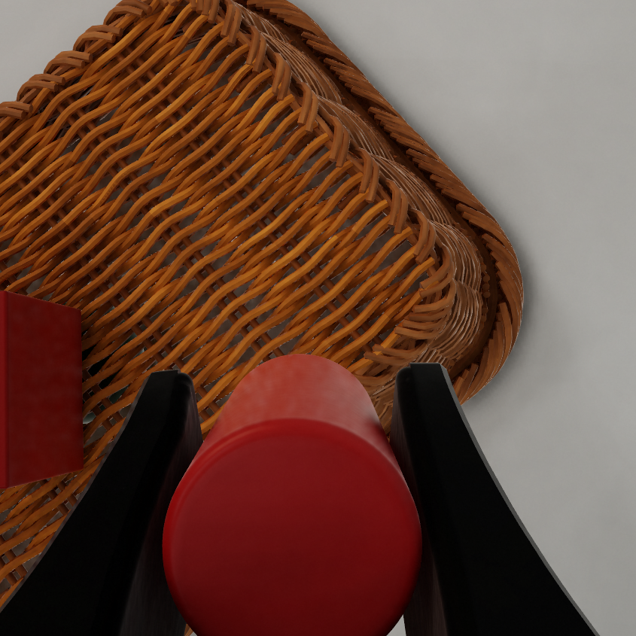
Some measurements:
(1) What's the camera's distance to the spot at pixel x=199, y=63, in centimeters? Use a full sentence.
Solution: From where the picture was taken, the spot at pixel x=199, y=63 is about 25 centimetres away.
(2) What distance separates the brown wicker basket located at x=461, y=287 from the camera, in centimeters? Use a full sentence.
Solution: From where the picture was taken, the brown wicker basket located at x=461, y=287 is about 25 centimetres away.
(3) Estimate the distance from the camera to the spot at pixel x=71, y=135. Report lengths in centimeters. Use a full sentence.
Solution: From the lens, the spot at pixel x=71, y=135 is about 25 centimetres away.
(4) What's the depth to the red cylinder located at x=318, y=491, in centimeters? Use a full sentence.
Solution: From the viewpoint of this photo, the red cylinder located at x=318, y=491 is 8 centimetres away.
(5) Check whether the distance from the camera to the spot at pixel x=52, y=327 exceeds 30 centimetres. Yes or no?
Solution: no
(6) From this vantage point, how far off is the spot at pixel x=223, y=445, in centimeters? Use a full sentence.
Solution: The photo places the spot at pixel x=223, y=445 at a depth of 8 centimetres.
